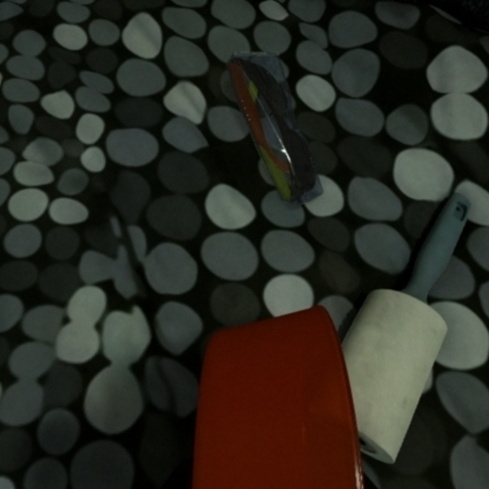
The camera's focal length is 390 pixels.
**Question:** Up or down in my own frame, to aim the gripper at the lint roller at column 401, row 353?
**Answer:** Down.

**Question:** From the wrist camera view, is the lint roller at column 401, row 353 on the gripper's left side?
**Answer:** Nope.

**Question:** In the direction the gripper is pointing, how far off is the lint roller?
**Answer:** 125 mm.

